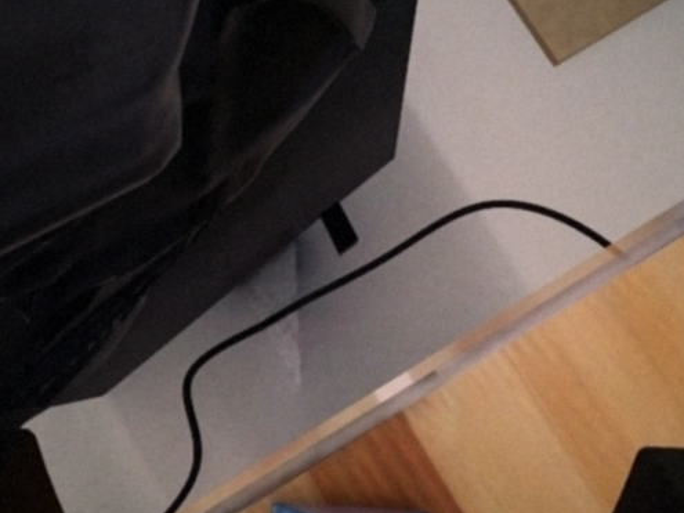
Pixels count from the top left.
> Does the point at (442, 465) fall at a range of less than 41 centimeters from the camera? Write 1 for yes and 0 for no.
1
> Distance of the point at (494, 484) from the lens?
17.0 centimeters
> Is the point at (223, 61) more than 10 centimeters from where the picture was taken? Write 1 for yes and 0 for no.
1
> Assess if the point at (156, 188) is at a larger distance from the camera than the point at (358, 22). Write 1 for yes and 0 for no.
0
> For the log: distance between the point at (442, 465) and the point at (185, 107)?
11.8 centimeters
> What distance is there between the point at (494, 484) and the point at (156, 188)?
13.2 centimeters
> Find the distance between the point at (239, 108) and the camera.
21.9 centimeters
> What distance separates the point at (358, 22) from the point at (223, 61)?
11.7 centimeters
